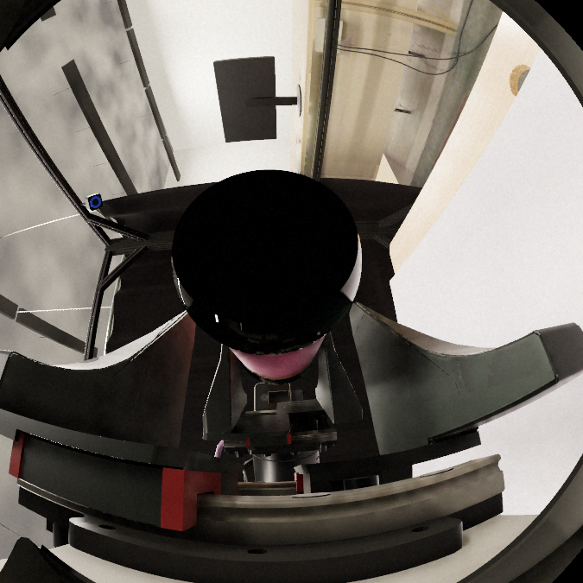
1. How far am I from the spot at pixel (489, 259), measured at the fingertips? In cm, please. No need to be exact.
Approximately 34 centimeters
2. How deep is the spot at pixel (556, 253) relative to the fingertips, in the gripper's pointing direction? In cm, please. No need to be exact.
Approximately 5 centimeters
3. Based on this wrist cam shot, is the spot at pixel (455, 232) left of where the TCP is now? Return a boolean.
False
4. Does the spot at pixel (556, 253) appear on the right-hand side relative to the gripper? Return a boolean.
True
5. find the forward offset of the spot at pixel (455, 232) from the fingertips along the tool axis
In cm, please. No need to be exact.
Approximately 21 centimeters
